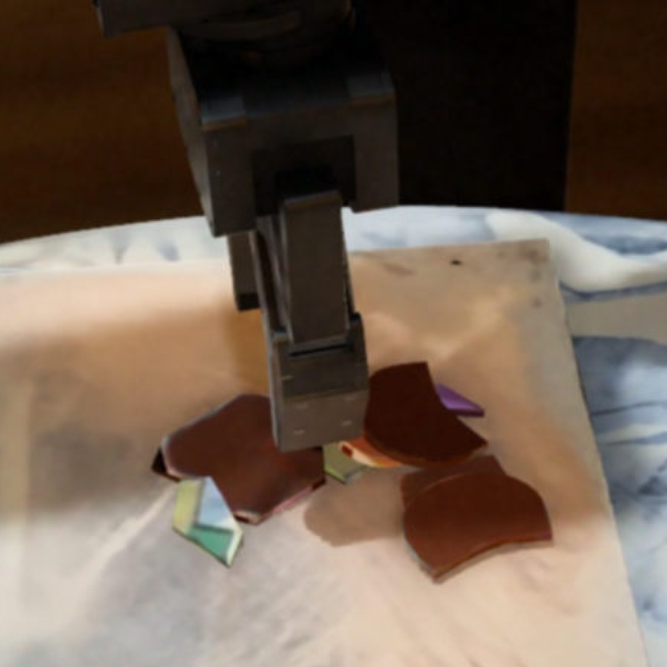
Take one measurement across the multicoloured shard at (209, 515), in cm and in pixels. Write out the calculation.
Real span ≈ 1.9 cm
Endpoints: (191, 543), (222, 497)
Span in the image = √((222 - 191)² + (543 - 497)²) = 55 px
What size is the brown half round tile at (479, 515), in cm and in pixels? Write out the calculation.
Real span ≈ 4.9 cm
Endpoints: (403, 541), (540, 495)
Span in the image = √((540 - 403)² + (541 - 495)²) = 145 px
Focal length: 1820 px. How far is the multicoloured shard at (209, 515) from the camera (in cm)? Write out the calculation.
Distance from the camera = focal length × real span / span in the image = 1820 × 1.9 / 55 = 62.9 cm
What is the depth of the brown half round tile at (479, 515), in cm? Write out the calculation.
Distance from the camera = focal length × real span / span in the image = 1820 × 4.9 / 145 = 61.5 cm
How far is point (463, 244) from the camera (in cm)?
71.1
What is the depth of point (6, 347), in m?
0.685
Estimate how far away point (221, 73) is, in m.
0.497
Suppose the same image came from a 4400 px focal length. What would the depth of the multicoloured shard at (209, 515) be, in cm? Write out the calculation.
Distance from the camera = focal length × real span / span in the image = 4400 × 1.9 / 55 = 152.0 cm
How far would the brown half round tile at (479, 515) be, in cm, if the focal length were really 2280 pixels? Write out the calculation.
Distance from the camera = focal length × real span / span in the image = 2280 × 4.9 / 145 = 77.0 cm
